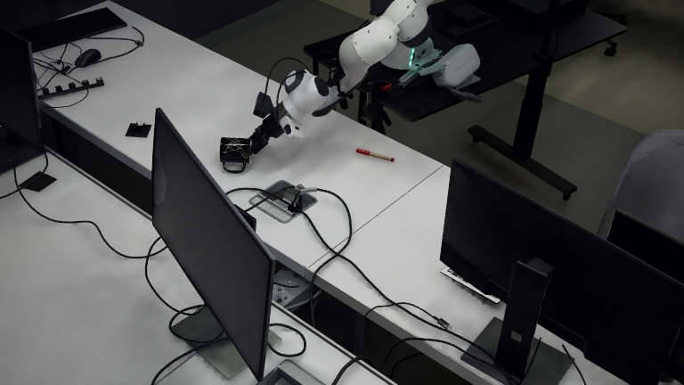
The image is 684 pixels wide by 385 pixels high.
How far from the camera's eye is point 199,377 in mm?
1984

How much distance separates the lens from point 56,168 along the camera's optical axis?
260.4 centimetres

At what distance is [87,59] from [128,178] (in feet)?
2.643

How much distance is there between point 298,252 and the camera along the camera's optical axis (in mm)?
2346

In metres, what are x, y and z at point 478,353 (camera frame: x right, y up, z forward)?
(0.345, -0.405, 2.070)

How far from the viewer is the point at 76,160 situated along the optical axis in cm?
365.7

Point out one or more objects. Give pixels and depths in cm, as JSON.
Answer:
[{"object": "long black bar", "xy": [78, 88], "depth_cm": 295.9}, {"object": "black mug", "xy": [232, 154], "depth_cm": 261.4}, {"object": "keyboard", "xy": [52, 31], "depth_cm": 327.4}, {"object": "power outlet hatch lid", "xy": [282, 215], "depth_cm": 247.0}, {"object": "mouse", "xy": [84, 58], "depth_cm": 309.5}, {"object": "monitor", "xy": [223, 247], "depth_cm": 176.7}]

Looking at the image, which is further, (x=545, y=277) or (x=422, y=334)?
(x=422, y=334)

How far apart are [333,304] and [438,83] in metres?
0.962

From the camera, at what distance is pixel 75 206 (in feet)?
8.084

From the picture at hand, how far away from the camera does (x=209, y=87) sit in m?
3.029

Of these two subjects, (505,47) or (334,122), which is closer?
(334,122)

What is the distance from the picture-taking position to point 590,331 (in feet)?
6.008

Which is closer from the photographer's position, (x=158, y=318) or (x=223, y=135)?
(x=158, y=318)

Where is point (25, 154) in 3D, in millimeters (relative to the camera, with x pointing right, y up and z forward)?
(-1020, 122, 2644)

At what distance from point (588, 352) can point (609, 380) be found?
0.204 meters

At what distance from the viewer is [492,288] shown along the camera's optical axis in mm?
2034

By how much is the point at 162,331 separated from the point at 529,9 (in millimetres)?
1941
